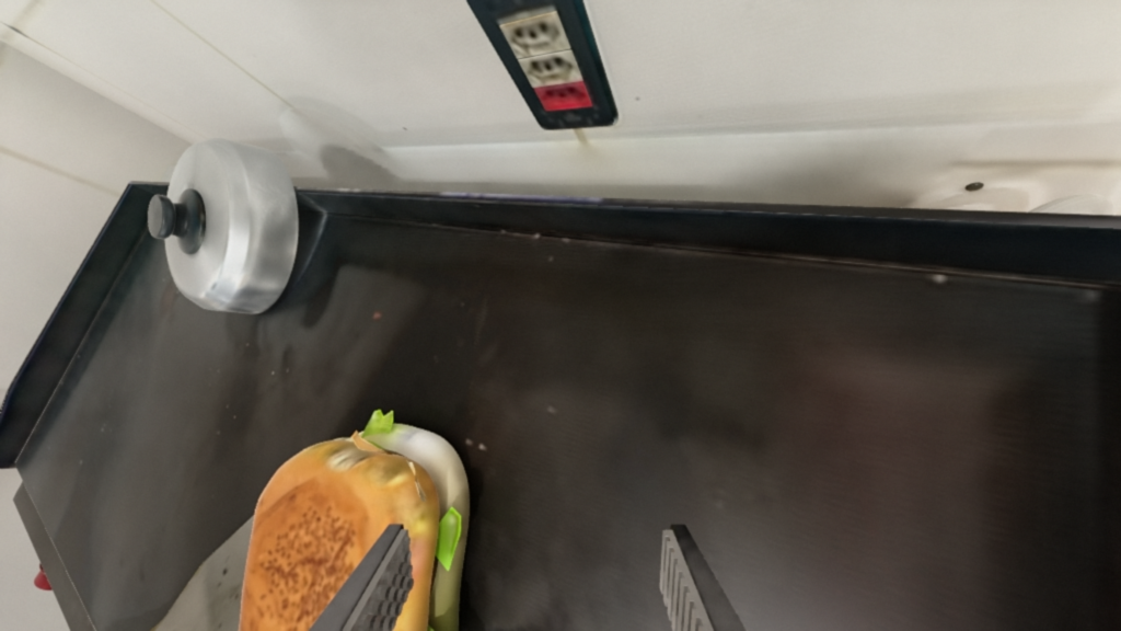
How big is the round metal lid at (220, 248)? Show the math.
True size ≈ 15.8 cm
Endpoints: (214, 309), (231, 140)
Size in the image = √((231 - 214)² + (309 - 140)²) = 170 px
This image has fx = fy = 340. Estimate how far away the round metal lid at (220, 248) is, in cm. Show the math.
Depth = focal length · true size / size in the image = 340 · 15.8 / 170 = 31.6 cm
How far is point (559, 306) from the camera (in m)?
0.23
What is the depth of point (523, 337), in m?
0.23
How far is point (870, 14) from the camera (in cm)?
16.5
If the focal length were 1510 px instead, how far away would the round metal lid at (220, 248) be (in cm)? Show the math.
Depth = focal length · true size / size in the image = 1510 · 15.8 / 170 = 140.3 cm
